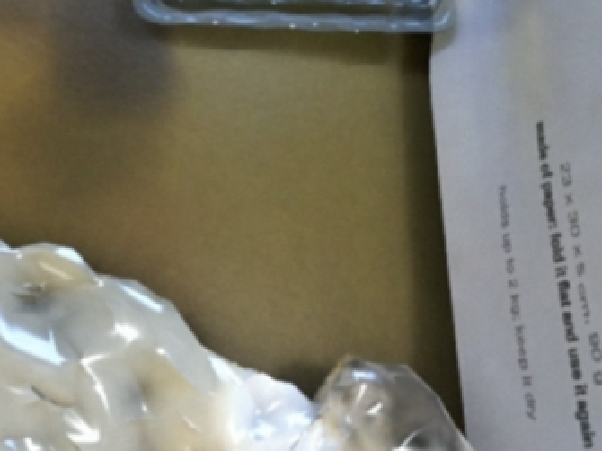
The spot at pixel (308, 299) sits 21.9cm from the camera.
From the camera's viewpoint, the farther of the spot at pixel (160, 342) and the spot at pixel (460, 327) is the spot at pixel (460, 327).
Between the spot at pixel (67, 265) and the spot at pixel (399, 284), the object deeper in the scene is the spot at pixel (399, 284).
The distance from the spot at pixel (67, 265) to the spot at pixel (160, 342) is 2.7cm.
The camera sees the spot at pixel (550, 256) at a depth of 20.3cm.
